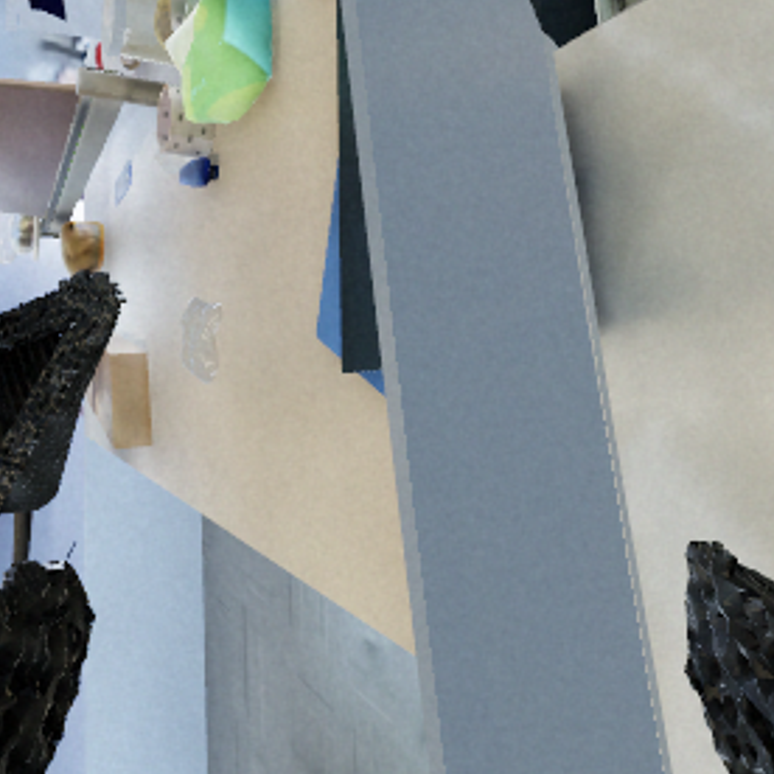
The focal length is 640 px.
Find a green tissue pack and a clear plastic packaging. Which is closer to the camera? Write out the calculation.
Green tissue pack: at (214, 77), depth ≈ 63.1 cm
Clear plastic packaging: at (197, 332), depth ≈ 79.3 cm
Comparison: 63.1 < 79.3
Closer: green tissue pack
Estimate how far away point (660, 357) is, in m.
0.219
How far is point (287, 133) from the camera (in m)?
0.592
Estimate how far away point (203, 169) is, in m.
0.766
